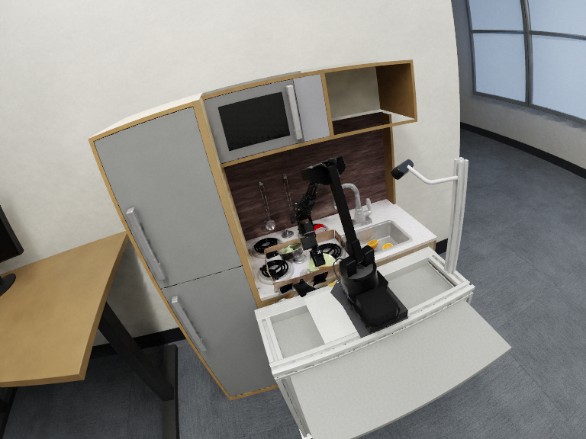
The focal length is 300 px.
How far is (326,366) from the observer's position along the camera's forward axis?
702mm

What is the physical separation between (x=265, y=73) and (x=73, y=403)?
193.8 centimetres

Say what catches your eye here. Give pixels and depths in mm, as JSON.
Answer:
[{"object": "microwave door", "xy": [247, 116], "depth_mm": 809}, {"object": "metal pot", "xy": [298, 250], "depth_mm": 1056}, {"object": "fridge door", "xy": [198, 307], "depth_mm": 904}, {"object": "freezer door", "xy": [191, 219], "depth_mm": 770}]

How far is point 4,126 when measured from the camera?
2.702ft

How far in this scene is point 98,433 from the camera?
1017 millimetres

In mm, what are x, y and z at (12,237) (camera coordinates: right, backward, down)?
(-1133, -860, 72)

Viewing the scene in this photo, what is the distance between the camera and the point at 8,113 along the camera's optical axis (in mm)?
812

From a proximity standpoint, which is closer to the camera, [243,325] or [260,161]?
[243,325]

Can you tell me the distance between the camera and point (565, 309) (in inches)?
44.04

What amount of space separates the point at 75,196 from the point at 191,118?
0.808 meters

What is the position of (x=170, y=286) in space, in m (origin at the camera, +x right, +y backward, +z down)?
(-0.366, -0.846, 0.200)

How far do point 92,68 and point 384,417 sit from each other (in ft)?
4.648

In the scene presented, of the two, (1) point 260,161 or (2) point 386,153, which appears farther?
(2) point 386,153

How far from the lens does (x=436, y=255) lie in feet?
3.049

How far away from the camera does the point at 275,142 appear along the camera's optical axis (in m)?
0.867

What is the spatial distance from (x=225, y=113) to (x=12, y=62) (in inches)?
39.19

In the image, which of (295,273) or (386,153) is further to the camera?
(386,153)

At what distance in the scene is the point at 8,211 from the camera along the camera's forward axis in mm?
975
